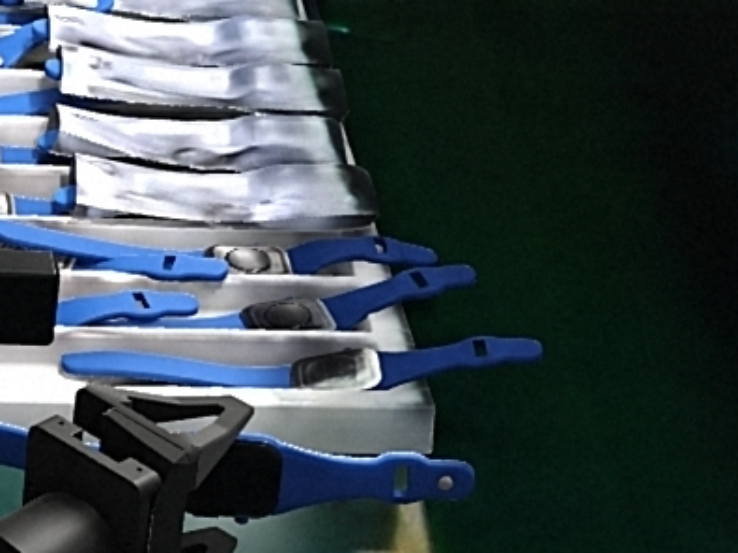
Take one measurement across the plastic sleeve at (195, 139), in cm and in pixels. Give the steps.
True size ≈ 17.3 cm
Edge pixels: (45, 132), (345, 147)
Size in pixels = √((345 − 45)² + (147 − 132)²) = 300 px
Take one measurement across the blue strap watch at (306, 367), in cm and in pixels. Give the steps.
True size ≈ 22.5 cm
Edge pixels: (110, 375), (539, 359)
Size in pixels = √((539 − 110)² + (375 − 359)²) = 429 px
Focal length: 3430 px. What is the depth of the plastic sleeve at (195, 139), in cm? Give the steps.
Depth = focal length × true size / size in pixels = 3430 × 17.3 / 300 = 197.8 cm
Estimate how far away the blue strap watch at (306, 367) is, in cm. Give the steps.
Depth = focal length × true size / size in pixels = 3430 × 22.5 / 429 = 179.9 cm
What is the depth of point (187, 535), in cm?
152.4
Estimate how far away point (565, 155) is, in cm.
208.8
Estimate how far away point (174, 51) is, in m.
2.05
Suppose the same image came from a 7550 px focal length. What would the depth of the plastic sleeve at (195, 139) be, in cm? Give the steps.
Depth = focal length × true size / size in pixels = 7550 × 17.3 / 300 = 435.4 cm
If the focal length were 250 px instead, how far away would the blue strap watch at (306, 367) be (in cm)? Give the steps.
Depth = focal length × true size / size in pixels = 250 × 22.5 / 429 = 13.1 cm
